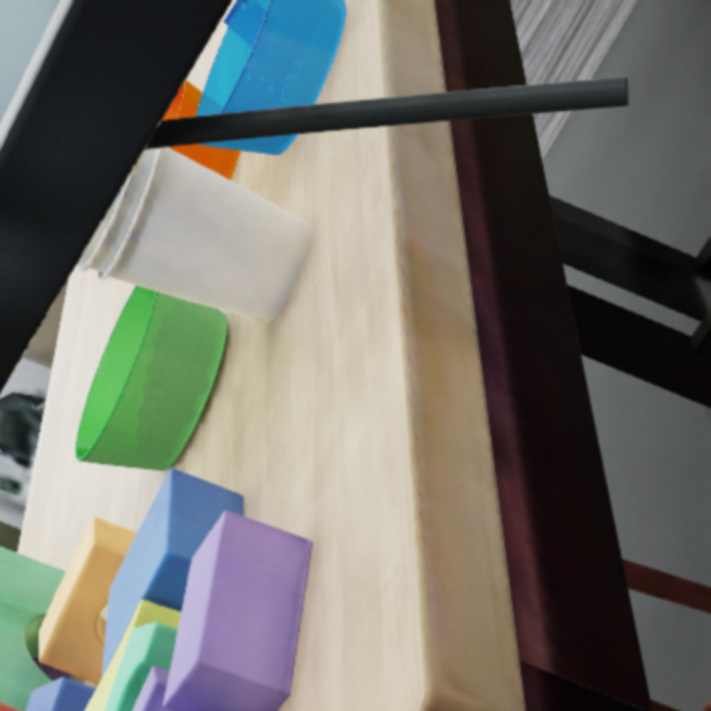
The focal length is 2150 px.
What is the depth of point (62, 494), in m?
1.547
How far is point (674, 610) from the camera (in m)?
2.862
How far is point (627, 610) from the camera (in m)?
0.821
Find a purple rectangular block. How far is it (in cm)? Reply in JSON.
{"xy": [245, 587], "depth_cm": 84.1}
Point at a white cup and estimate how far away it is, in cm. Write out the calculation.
Pixel: (215, 266)
Edge pixels: (135, 214), (292, 288)
Apparent span = √((292 - 135)² + (288 - 214)²) = 174 px
True span ≈ 8.9 cm
Depth = focal length · true span / apparent span = 2150 · 8.9 / 174 = 110.0 cm
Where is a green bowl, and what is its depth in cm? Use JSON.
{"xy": [166, 360], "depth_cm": 115.8}
